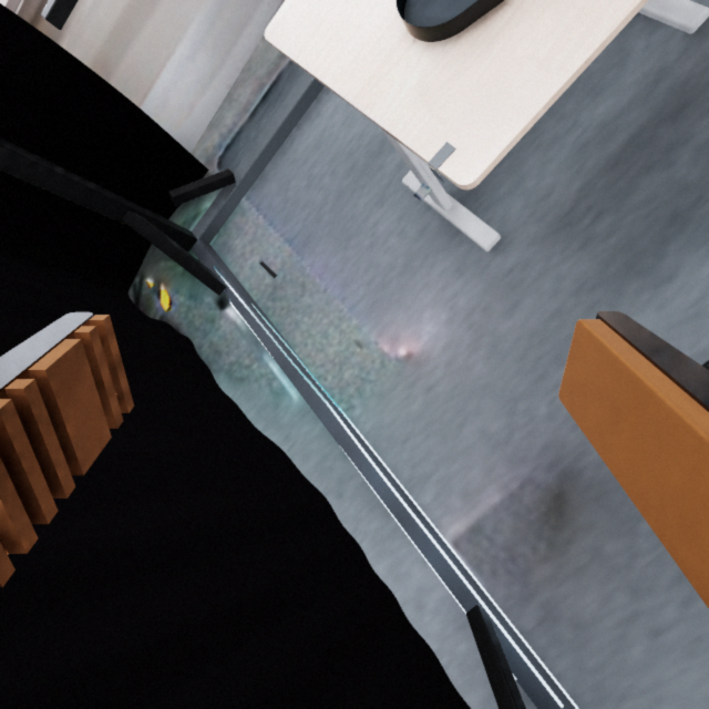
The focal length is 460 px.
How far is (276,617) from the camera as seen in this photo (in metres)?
0.930

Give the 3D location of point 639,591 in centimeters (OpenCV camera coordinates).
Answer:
(62.9, 52.2, 101.9)

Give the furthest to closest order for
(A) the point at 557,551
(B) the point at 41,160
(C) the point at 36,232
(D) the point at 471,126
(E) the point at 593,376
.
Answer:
(C) the point at 36,232 > (B) the point at 41,160 > (A) the point at 557,551 > (D) the point at 471,126 > (E) the point at 593,376

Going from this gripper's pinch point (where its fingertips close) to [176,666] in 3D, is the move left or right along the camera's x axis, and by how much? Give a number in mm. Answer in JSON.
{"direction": "left", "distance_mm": 276}

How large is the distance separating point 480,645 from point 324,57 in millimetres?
1253

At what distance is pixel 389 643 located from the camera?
3.623 feet

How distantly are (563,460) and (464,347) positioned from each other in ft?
1.243

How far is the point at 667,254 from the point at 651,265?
0.039 meters

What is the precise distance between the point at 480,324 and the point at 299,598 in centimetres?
81.8

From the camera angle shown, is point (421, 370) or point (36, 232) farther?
point (36, 232)

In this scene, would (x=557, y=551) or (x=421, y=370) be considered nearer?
(x=557, y=551)

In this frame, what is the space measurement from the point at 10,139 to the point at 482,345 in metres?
1.511

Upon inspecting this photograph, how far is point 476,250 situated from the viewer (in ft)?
4.299

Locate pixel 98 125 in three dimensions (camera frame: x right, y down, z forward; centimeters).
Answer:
(-81.9, -73.0, 147.5)

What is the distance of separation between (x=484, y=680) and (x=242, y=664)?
0.670 meters

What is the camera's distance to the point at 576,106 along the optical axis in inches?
48.79

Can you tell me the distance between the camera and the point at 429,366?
1326 mm

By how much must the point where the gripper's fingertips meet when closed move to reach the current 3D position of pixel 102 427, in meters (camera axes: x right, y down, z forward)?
(-0.034, 0.009, -0.007)

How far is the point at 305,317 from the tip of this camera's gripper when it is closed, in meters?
1.501

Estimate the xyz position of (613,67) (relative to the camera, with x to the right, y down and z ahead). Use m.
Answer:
(0.678, -0.753, 1.210)

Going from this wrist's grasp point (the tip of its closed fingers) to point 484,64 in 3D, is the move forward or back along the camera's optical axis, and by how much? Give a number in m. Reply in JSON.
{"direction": "forward", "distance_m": 0.620}

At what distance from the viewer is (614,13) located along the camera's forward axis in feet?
2.013

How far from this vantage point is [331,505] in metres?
1.406

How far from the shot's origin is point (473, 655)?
115.8 cm

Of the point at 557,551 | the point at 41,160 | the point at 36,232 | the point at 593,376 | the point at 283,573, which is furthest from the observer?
the point at 36,232

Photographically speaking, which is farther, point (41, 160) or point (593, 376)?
point (41, 160)

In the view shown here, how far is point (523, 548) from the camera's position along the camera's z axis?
3.743 ft
